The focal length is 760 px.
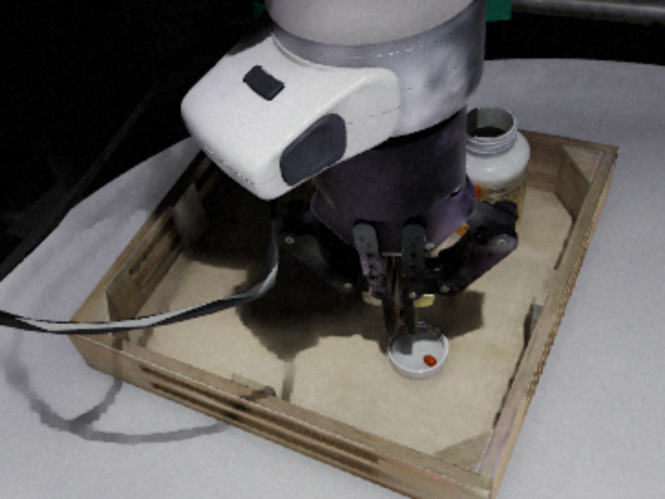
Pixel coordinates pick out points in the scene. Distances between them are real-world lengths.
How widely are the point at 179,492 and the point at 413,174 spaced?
0.265 metres

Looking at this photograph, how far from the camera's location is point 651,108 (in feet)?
2.143

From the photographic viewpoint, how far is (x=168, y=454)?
49.0 centimetres

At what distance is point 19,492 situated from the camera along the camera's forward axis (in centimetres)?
48.3

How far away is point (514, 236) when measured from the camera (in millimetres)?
395

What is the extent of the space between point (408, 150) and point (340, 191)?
0.042m

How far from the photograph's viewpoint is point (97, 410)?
519 millimetres

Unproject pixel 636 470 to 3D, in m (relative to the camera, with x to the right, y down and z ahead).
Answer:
(0.176, 0.130, 0.453)

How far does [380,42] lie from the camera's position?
0.937ft

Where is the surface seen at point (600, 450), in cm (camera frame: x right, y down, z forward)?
(15.9, 12.1, 46.3)

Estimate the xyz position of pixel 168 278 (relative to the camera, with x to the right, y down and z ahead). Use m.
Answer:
(-0.131, 0.023, 0.590)

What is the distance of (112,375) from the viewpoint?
0.532 m

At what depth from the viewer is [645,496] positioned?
44.3 cm

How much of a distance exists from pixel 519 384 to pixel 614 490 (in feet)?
0.275

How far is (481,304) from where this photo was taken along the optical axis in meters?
0.540
